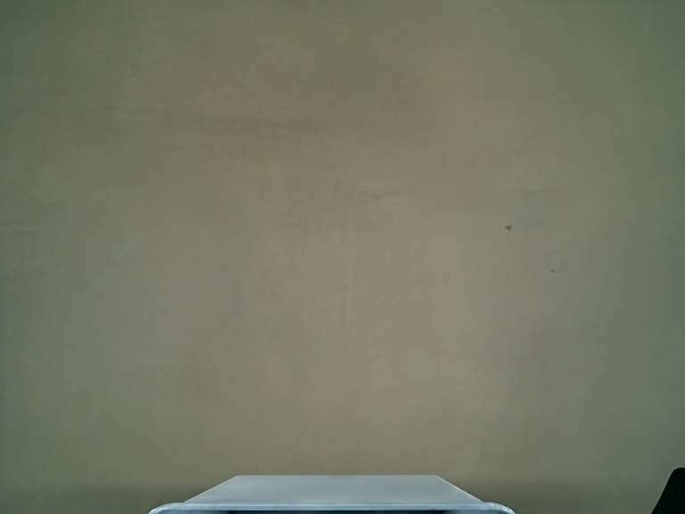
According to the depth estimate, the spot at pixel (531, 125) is 12.9 in from the camera.
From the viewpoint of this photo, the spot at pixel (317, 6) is 13.7 in away.
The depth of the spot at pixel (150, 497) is 10.8 in.
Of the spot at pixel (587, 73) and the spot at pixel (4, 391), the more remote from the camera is the spot at pixel (587, 73).
